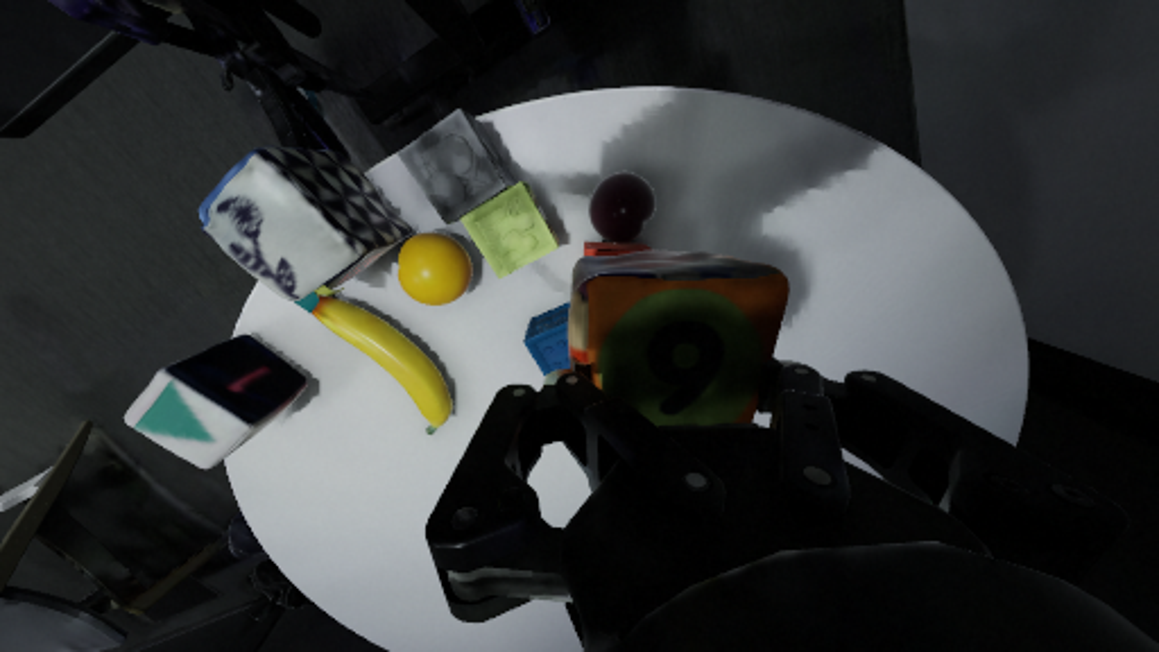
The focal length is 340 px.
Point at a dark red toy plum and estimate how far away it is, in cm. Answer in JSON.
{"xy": [607, 211], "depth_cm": 25.3}
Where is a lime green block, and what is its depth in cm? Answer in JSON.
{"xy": [510, 241], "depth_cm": 25.5}
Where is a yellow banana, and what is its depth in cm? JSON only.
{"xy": [422, 379], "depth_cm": 32.6}
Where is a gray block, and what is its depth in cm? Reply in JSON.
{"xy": [460, 159], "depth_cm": 22.9}
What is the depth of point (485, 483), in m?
0.08
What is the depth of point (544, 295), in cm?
32.7
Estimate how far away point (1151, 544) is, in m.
0.64
